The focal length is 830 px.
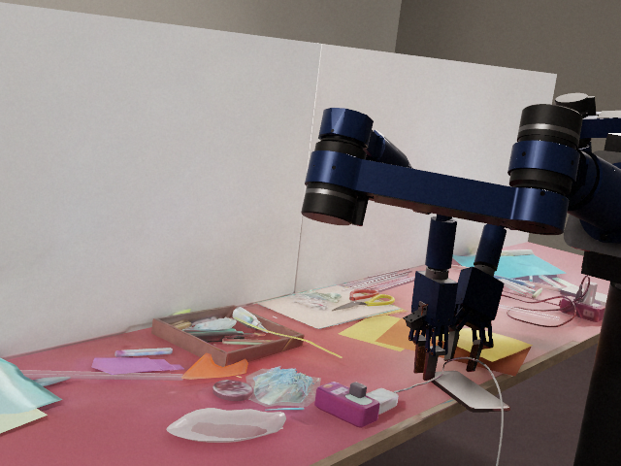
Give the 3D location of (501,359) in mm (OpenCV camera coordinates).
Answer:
(398, 265, 1737)

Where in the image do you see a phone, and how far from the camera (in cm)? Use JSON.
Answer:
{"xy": [486, 402], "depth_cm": 149.1}

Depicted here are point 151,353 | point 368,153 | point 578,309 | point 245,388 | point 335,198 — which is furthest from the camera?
point 578,309

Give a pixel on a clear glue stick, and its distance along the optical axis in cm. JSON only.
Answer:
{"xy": [78, 377], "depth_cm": 140.6}

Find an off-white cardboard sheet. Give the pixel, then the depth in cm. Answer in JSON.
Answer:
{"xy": [310, 317], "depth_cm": 185.3}

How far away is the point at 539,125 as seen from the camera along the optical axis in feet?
3.72

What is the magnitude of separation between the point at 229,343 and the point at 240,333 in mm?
35

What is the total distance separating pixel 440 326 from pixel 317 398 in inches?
10.60

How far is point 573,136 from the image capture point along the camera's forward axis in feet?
3.73

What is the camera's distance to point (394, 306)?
2.01 metres

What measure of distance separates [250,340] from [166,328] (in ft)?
0.55

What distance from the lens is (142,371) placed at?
1.46 meters

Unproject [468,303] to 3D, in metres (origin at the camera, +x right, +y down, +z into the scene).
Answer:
(0.306, 0.136, 1.613)

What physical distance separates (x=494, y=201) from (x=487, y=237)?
55.7cm

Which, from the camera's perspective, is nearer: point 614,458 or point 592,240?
point 592,240

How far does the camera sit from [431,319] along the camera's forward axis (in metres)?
1.50

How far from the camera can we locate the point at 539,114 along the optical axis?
3.738 feet

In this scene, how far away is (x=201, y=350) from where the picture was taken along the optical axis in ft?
5.13

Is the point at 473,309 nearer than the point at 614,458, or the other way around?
the point at 614,458

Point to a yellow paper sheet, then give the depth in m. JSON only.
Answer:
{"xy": [375, 326], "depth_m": 1.859}

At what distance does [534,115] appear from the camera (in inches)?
45.04

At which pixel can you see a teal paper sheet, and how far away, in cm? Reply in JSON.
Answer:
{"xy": [10, 395], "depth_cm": 129.2}
